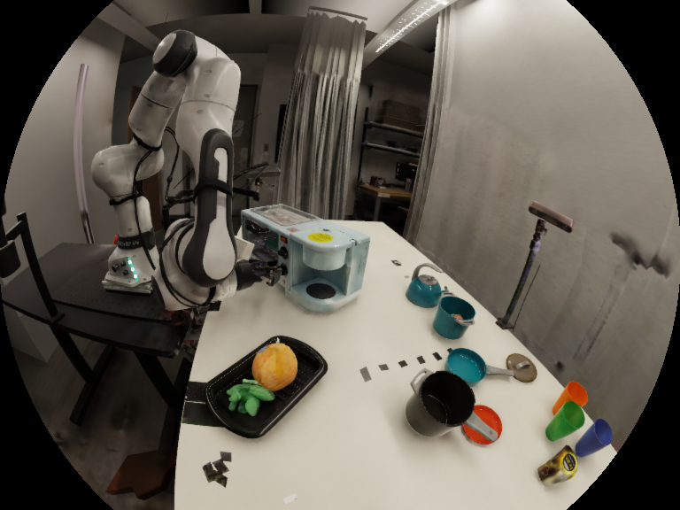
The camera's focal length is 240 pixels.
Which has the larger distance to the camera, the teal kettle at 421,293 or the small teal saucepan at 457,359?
The teal kettle.
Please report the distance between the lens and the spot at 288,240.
61.3 cm.
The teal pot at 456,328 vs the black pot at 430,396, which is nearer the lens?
The black pot.
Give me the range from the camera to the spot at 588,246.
50.4 cm.
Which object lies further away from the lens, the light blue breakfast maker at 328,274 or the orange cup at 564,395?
The light blue breakfast maker.
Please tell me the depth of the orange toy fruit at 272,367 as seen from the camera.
36.9 cm.
